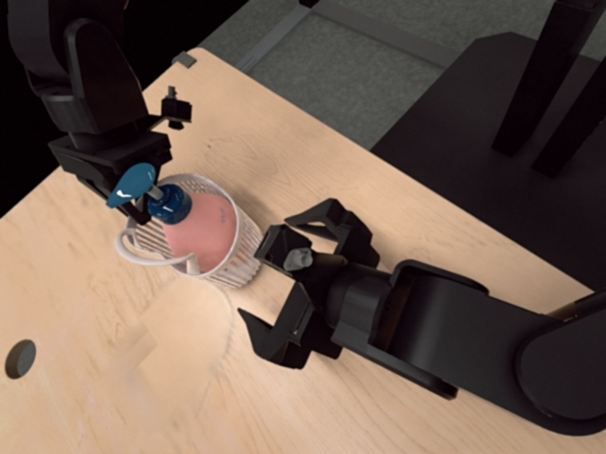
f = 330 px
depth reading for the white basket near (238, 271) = 35.4 cm
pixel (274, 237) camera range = 19.9 cm
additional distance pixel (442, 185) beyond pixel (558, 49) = 26.2 cm
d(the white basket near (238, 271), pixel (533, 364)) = 26.4 cm
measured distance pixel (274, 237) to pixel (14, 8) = 27.1 cm
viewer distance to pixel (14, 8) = 25.1 cm
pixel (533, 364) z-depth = 17.0 cm
